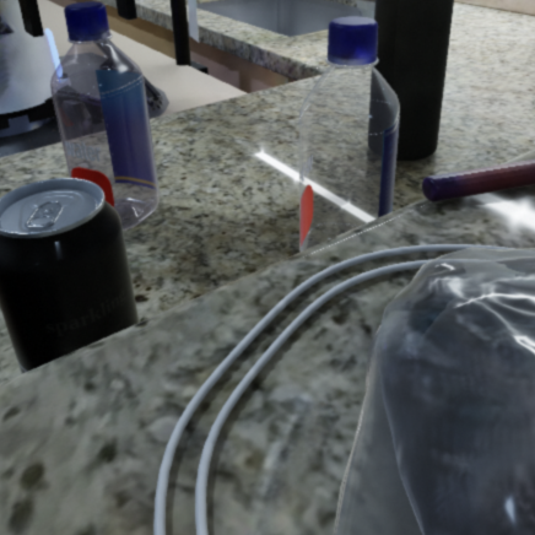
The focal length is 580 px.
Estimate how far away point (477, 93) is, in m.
0.757
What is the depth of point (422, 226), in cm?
26.5
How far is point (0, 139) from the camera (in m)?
0.795
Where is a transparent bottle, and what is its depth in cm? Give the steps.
Position in the image: (115, 103)
Edges: (61, 139), (150, 126)
Apparent size = √((150 − 61)² + (139 − 126)²) = 90 px
True size ≈ 7.0 cm
Distance = focal length × true size / apparent size = 580 × 7.0 / 90 = 45.1 cm
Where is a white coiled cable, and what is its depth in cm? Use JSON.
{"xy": [158, 518], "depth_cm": 14.4}
